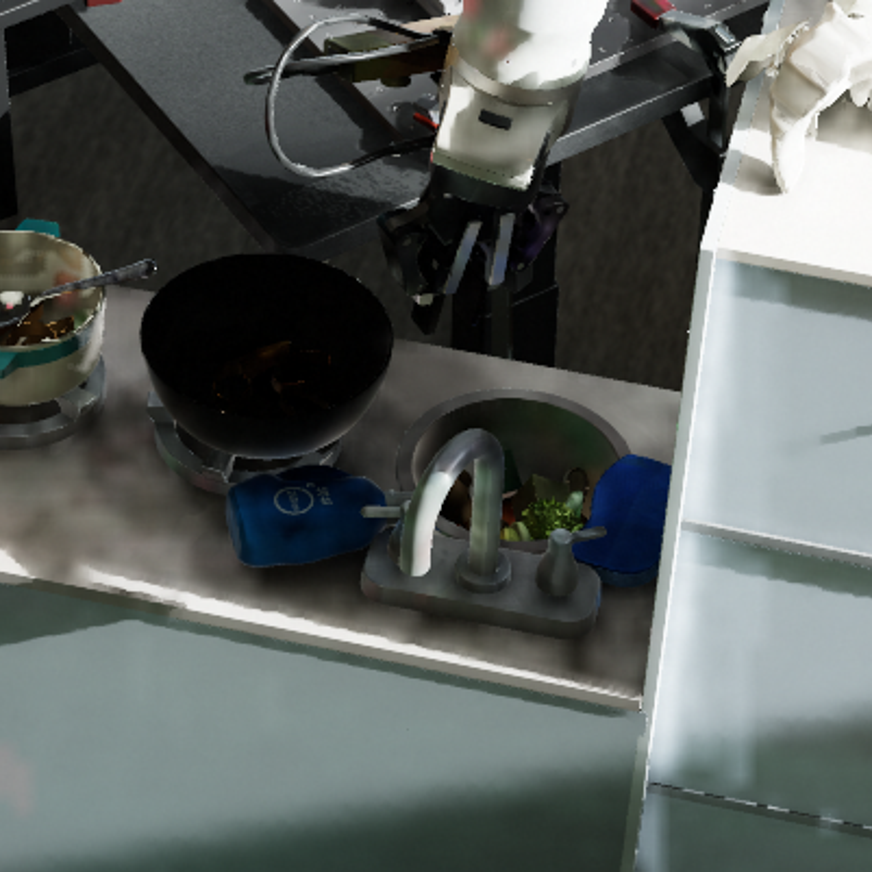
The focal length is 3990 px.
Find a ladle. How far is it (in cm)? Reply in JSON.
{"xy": [1, 303], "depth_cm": 276.8}
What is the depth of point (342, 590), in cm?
264.5
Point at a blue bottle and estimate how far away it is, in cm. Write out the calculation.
Pixel: (288, 525)
Endpoints: (228, 529), (384, 498)
Size in pixels = √((384 − 228)² + (529 − 498)²) = 159 px
Physical size ≈ 10.6 cm
Distance = focal length × physical size / size in pixels = 3990 × 10.6 / 159 = 266.0 cm
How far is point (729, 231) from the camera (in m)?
2.335
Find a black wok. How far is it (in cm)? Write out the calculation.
Pixel: (209, 333)
Endpoints: (143, 355), (390, 355)
Size in pixels = 390 − 143 = 247 px
Physical size ≈ 16.8 cm
Distance = focal length × physical size / size in pixels = 3990 × 16.8 / 247 = 271.4 cm
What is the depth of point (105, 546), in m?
2.667
